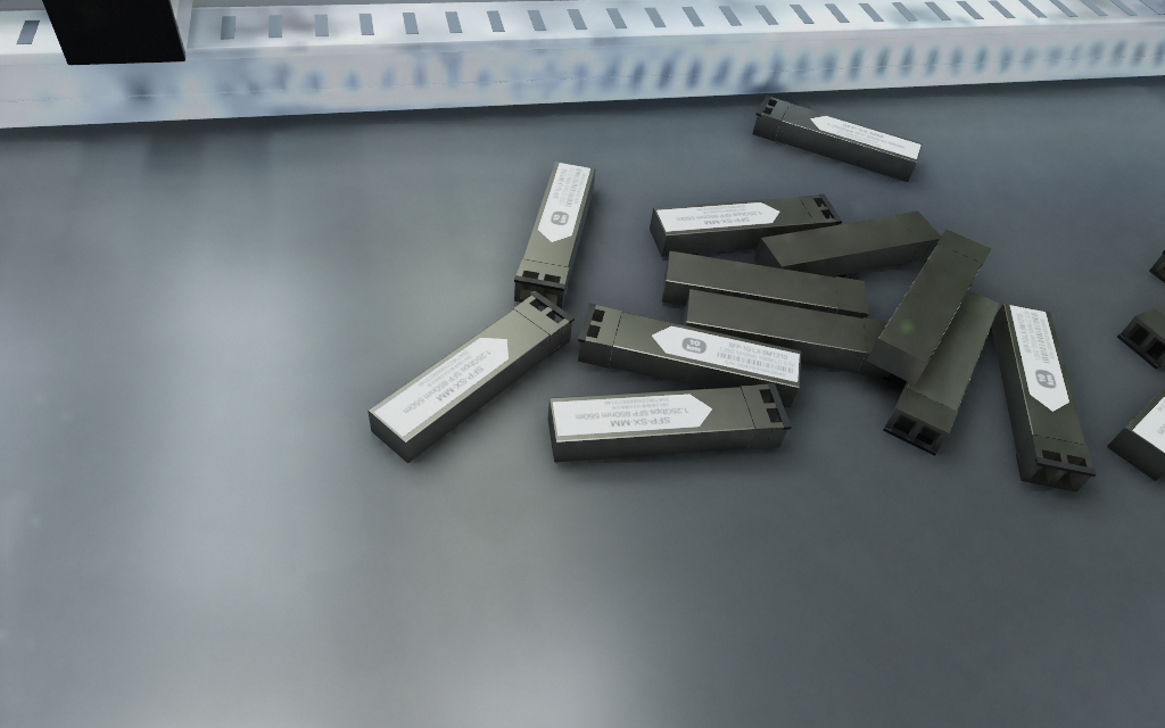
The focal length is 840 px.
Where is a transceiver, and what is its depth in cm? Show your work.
Position in the image: (737, 362)
Opposite edges: (580, 331), (799, 380)
Span in pixels = √((799 − 580)² + (380 − 331)²) = 224 px
Actual span ≈ 5.7 cm
Distance from the camera = focal length × actual span / span in pixels = 840 × 5.7 / 224 = 21.4 cm
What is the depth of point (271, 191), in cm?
25.7
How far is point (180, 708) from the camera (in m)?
0.15
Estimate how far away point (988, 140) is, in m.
0.31
